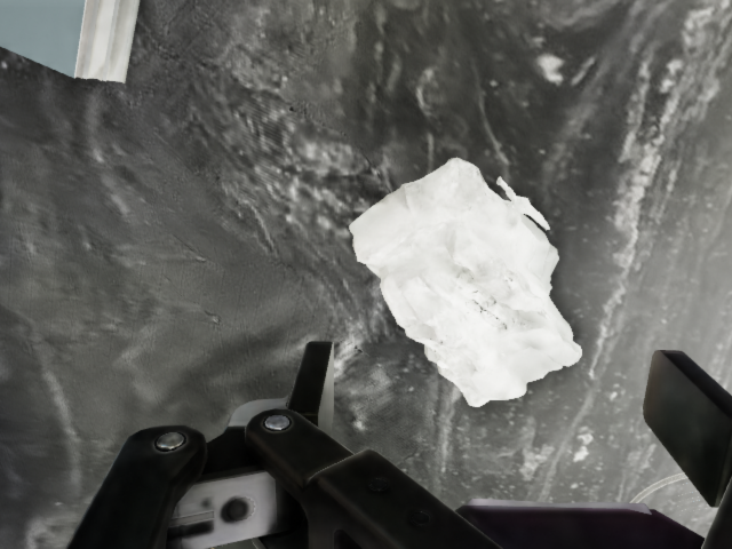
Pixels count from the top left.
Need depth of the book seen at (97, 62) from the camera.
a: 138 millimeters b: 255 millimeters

b

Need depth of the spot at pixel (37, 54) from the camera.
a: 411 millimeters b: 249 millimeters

b

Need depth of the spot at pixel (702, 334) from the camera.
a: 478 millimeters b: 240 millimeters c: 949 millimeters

b

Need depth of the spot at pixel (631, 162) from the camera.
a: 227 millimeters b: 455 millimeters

a

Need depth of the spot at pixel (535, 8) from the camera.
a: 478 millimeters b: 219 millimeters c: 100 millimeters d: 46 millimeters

b

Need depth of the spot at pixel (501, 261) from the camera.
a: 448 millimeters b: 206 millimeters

b

